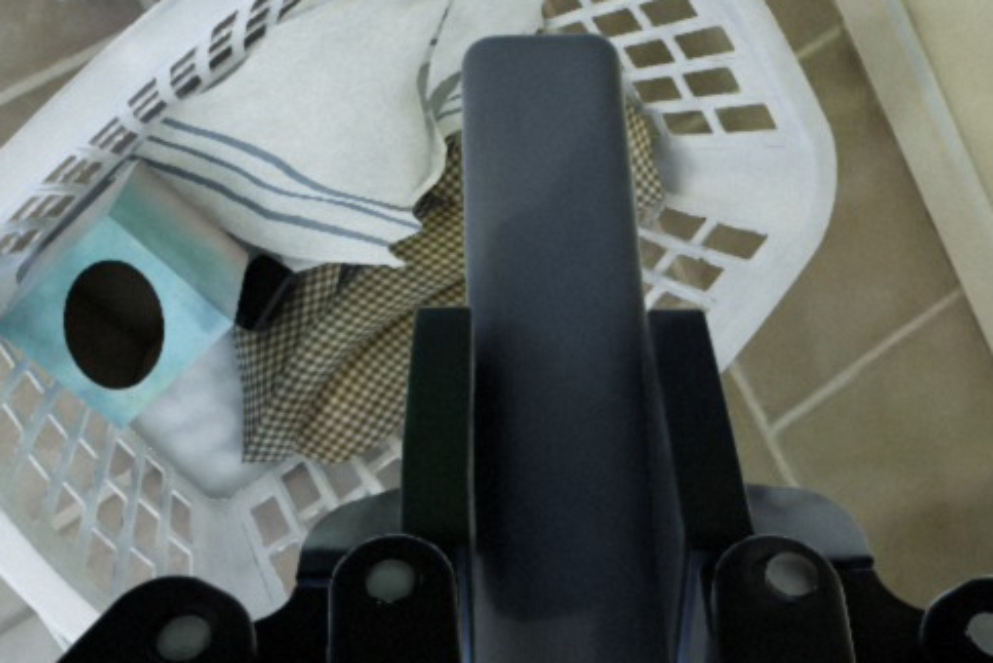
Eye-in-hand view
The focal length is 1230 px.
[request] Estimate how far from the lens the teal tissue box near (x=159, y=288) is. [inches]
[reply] around 32.4 inches
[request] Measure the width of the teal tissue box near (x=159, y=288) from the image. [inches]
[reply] around 6.3 inches
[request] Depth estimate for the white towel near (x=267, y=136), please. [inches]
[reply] around 35.1 inches
